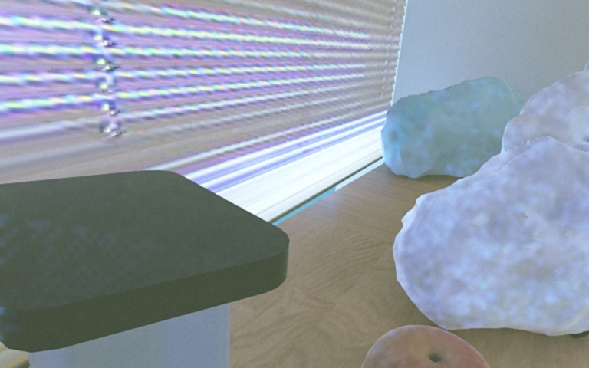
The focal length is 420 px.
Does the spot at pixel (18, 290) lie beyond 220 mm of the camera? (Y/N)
N
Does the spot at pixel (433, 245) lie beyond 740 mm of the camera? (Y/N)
N
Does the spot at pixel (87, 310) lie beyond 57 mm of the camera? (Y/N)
Y
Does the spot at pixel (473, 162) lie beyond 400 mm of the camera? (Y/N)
Y
